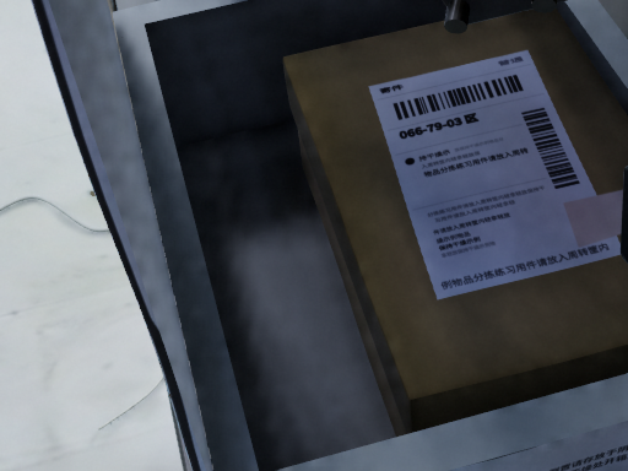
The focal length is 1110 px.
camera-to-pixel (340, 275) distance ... 504 millimetres
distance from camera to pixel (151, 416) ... 1984 millimetres
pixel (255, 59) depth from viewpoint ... 545 millimetres
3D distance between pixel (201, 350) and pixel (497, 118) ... 176 millimetres
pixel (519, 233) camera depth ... 426 millimetres
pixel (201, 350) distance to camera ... 374 millimetres
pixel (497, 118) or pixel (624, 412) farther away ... pixel (497, 118)
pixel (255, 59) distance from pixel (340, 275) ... 120 millimetres
